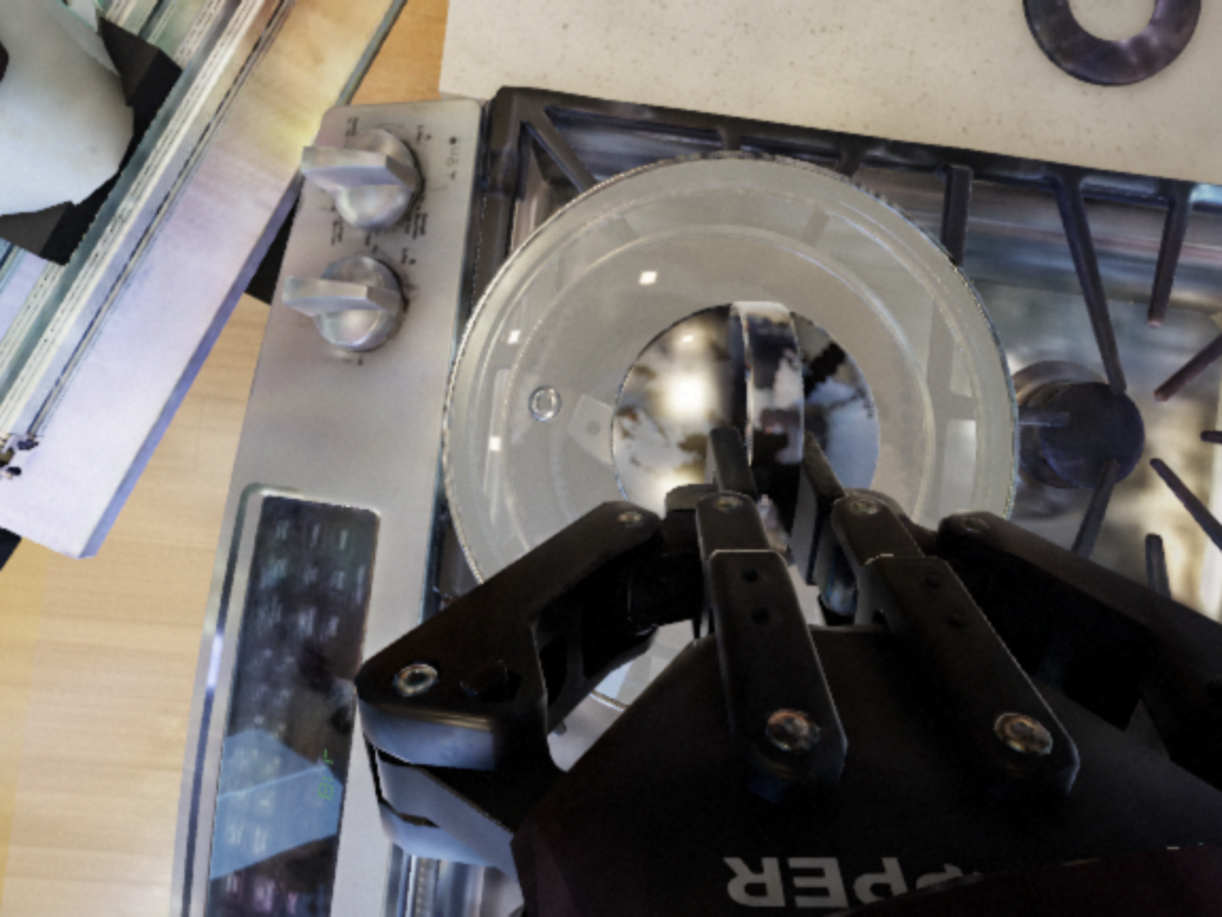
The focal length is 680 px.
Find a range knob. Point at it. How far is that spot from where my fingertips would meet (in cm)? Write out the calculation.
Where the fingertips would meet: at (755, 466), depth: about 17.4 cm
Range knob: at (370, 170), depth: about 35.4 cm
Forward = object depth - fingertip depth = 35.4 - 17.4 = 18.0 cm
Right of the fingertips: about -17.6 cm
Down from the fingertips: about -15.2 cm
Straight-line distance = sqrt(forward^2 + right^2 + down^2) = sqrt(18.0^2 + (-17.6)^2 + (-15.2)^2) = 29.4 cm
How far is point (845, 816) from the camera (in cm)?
7.1
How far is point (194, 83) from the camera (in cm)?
51.2
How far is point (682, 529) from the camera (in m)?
0.129
